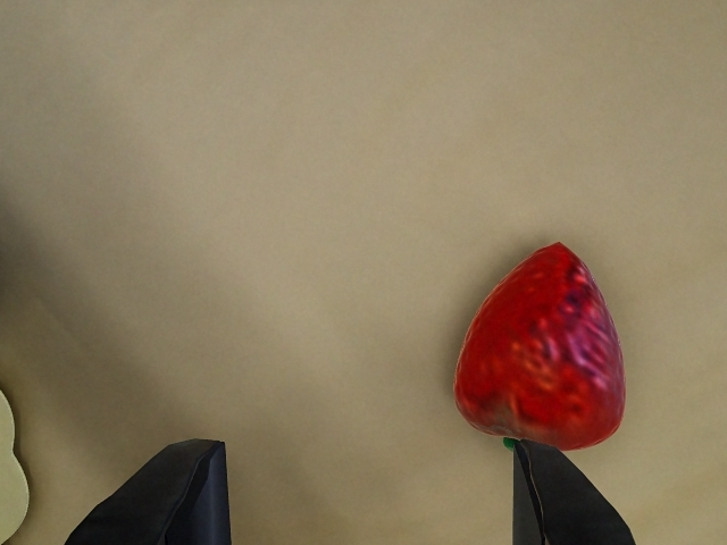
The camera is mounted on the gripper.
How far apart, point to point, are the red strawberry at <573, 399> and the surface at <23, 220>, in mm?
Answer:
140 mm
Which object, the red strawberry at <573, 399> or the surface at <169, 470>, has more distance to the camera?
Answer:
The red strawberry at <573, 399>
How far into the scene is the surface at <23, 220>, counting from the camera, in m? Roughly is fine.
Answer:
0.22 m
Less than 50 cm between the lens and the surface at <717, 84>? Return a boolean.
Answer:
True
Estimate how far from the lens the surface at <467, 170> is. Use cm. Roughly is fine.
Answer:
22 cm
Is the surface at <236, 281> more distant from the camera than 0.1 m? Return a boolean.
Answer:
True
